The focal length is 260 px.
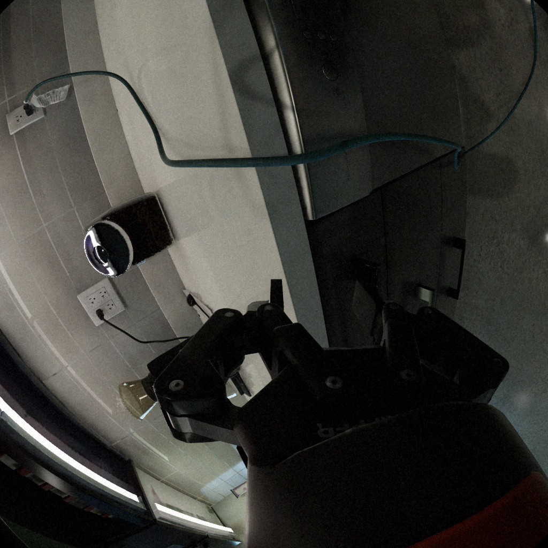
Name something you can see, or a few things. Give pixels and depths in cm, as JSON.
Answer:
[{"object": "clear jar", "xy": [149, 211], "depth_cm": 49.8}, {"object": "jar lid", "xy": [111, 260], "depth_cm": 47.4}]

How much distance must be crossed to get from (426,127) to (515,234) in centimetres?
63.2

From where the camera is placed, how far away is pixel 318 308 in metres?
0.30

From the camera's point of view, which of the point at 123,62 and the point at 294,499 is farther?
the point at 123,62

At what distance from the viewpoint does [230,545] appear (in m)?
0.91

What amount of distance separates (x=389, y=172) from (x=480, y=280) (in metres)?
0.86

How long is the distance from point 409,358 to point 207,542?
1528mm

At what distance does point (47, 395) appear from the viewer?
562mm

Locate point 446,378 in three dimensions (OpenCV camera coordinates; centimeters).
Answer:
(6.4, 3.9, 7.7)

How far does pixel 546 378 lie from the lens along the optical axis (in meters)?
0.62

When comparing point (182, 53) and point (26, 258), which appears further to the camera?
point (26, 258)

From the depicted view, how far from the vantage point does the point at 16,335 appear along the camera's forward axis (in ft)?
1.61

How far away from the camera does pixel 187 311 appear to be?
0.83 meters

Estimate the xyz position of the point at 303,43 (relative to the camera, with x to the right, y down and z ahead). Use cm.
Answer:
(2.6, -20.9, 16.9)

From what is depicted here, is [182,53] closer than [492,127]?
Yes

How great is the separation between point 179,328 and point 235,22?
0.84m

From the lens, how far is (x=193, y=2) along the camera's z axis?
0.13 metres

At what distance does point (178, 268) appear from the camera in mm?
735
